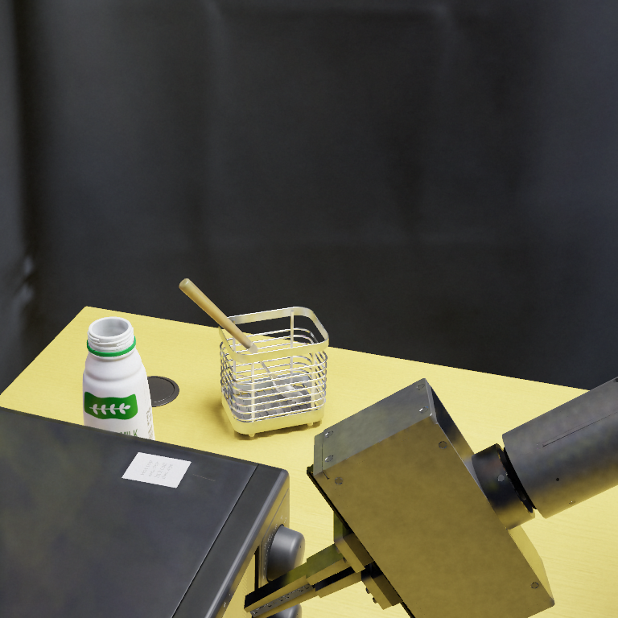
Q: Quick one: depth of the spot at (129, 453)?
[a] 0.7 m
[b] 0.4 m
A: [a]
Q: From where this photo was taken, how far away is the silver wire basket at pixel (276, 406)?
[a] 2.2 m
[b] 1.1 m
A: [b]
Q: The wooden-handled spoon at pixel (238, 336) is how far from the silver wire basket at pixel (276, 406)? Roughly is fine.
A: 0.1 m
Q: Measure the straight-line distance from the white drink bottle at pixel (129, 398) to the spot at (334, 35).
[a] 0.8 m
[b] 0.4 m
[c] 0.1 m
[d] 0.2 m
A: [a]
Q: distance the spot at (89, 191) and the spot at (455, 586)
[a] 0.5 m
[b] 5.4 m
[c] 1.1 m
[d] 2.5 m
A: [c]
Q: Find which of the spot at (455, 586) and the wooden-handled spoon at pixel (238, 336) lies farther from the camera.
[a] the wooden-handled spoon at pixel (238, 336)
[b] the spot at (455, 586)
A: [a]
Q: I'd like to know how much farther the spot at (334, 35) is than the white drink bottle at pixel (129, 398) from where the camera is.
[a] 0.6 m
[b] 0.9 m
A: [a]
